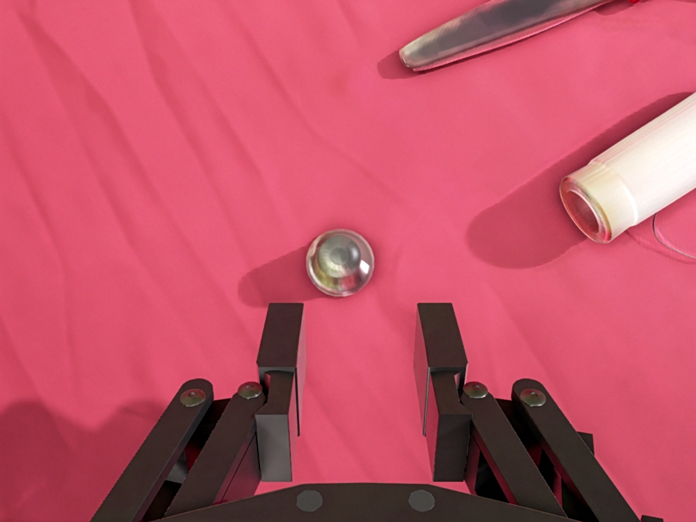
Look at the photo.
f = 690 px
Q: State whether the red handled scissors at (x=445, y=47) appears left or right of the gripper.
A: Right.
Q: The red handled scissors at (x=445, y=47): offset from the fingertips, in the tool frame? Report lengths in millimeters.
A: Right: 26 millimeters / up: 40 millimeters / forward: 88 millimeters.
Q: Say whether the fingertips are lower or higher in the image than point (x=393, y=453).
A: Higher.
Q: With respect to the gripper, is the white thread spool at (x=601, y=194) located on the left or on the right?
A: Right.
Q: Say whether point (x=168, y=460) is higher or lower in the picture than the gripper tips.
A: Lower.
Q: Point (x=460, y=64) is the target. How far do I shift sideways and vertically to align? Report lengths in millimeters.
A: Right: 32 millimeters / up: 34 millimeters.
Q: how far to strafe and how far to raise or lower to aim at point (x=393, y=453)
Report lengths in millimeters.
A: Right: 11 millimeters / down: 56 millimeters.
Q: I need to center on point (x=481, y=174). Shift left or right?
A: Right.
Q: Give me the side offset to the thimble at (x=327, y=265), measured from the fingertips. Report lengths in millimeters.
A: Left: 8 millimeters.
